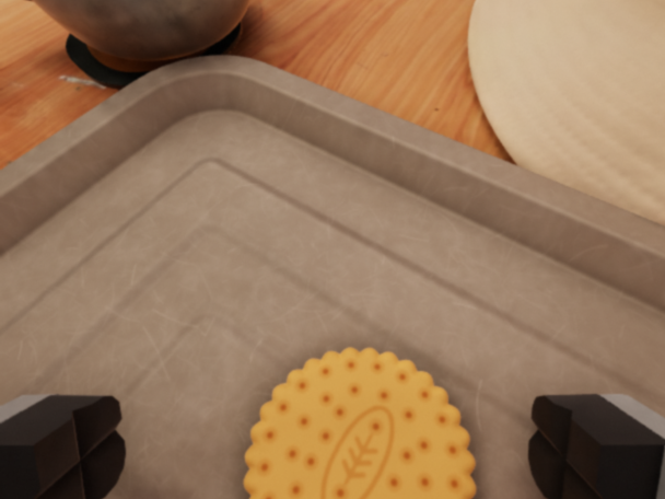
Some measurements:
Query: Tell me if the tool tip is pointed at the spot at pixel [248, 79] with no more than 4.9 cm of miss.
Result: No
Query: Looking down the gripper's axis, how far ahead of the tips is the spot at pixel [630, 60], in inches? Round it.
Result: 2 in
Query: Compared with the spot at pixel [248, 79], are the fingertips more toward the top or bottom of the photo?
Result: Bottom
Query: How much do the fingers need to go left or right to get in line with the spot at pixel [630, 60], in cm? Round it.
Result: Right: 9 cm
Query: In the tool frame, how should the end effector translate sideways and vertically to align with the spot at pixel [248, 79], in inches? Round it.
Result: Left: 1 in, then up: 4 in
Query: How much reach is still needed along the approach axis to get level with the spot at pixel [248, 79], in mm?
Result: 84 mm
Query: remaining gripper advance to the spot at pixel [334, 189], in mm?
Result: 62 mm
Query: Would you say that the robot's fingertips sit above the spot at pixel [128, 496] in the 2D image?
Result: Yes
